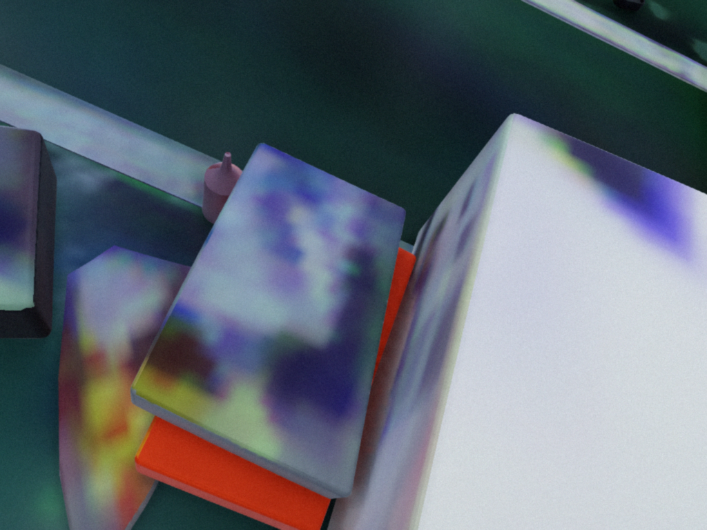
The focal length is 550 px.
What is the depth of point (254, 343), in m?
0.291
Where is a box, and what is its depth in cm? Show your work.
Location: (258, 296)
Opposite edges: (190, 269), (376, 358)
Span in the image = √((376 − 190)² + (358 − 269)²) = 206 px
Real span ≈ 11.5 cm
Distance from the camera = focal length × real span / span in the image = 550 × 11.5 / 206 = 30.7 cm
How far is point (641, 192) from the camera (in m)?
0.326
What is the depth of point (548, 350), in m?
0.262
